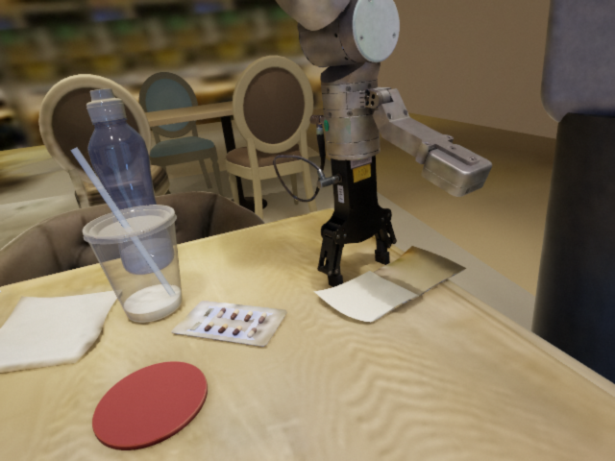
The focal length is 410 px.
The point at (152, 423): less than 0.1 metres from camera? No.
Estimate the distance that separates the drinking straw @ (78, 153) and the red coaster @ (126, 413). (in m) Answer in a sentence. The actual distance between the drinking straw @ (78, 153) and the red coaster @ (126, 413) is close to 0.25 metres.
Quick one: the white napkin @ (46, 333) or the red coaster @ (126, 413), which is farther out from the camera? Answer in a sentence. Depth comparison of the red coaster @ (126, 413) and the white napkin @ (46, 333): the farther is the white napkin.
Let me know whether the clear plastic cup @ (159, 290) is farther from the camera than 0.9 metres. No.
Give the 3D distance separating the white napkin @ (46, 333) and the point at (370, 84). (in m) Answer in a sentence. A straight line from the white napkin @ (46, 333) to the point at (370, 84) would be 0.42 metres long.
The curved rectangular packet @ (394, 286) to the point at (430, 159), how far (m)? Reply in plain English. Straight-line distance, the curved rectangular packet @ (394, 286) to the point at (430, 159): 0.16 metres.
What distance is the curved rectangular packet @ (394, 286) from the camera at (m)? Answer in a sentence. The distance between the lens and the curved rectangular packet @ (394, 286) is 0.45 metres.
